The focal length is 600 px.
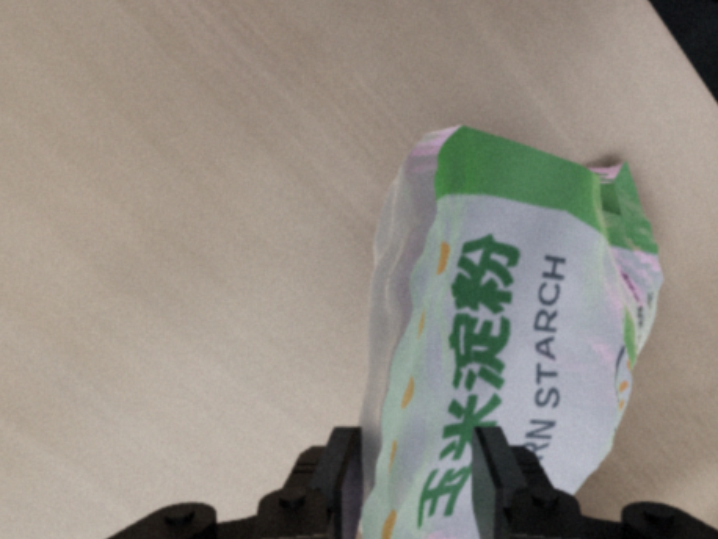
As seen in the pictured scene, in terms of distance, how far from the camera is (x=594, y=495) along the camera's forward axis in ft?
1.024

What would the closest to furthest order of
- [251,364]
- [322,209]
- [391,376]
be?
[391,376] → [322,209] → [251,364]

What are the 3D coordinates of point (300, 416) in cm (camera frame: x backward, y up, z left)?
(-29.7, -7.2, 2.8)

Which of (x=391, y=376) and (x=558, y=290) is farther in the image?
(x=558, y=290)

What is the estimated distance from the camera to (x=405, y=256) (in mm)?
137

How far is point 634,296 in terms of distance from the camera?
0.232 metres

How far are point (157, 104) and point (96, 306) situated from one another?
0.094 m

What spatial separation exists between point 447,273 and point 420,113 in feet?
0.379

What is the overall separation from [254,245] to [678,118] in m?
0.194

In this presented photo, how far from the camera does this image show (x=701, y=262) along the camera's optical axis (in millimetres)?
273

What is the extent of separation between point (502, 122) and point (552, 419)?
131mm

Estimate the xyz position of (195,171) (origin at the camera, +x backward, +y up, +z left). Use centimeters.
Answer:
(-26.2, 4.1, 6.8)

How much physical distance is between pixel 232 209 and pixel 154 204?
0.033 meters

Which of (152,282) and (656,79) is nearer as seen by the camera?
(656,79)

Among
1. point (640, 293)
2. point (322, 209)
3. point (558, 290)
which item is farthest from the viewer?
point (322, 209)

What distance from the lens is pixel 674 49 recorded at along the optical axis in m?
0.245

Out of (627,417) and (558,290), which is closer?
(558,290)

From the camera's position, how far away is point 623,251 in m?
0.239

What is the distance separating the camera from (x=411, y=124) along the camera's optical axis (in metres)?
0.255

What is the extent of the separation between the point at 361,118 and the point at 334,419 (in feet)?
0.473

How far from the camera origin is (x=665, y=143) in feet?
0.841

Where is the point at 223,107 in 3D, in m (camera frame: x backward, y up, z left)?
(-0.254, 0.066, 0.055)

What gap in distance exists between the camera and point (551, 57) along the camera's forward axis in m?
0.246
